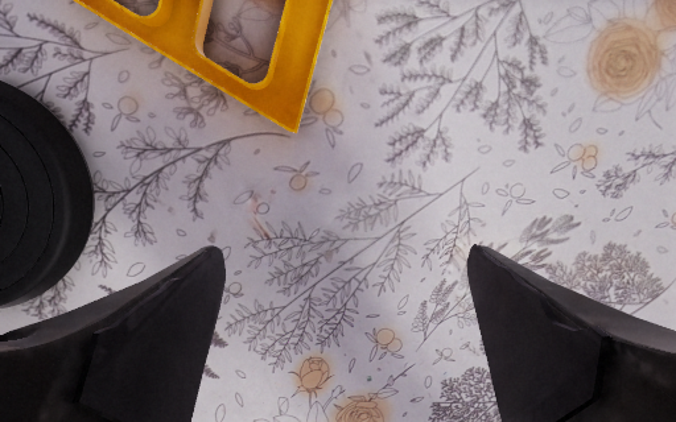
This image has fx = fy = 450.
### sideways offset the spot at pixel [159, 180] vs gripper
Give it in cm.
left by 9.2 cm

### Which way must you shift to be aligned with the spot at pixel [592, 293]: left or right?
right

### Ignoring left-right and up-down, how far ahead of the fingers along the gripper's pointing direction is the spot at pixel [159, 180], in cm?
6.9 cm

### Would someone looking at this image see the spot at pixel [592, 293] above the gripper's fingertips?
no

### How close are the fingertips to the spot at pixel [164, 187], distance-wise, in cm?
12.3 cm

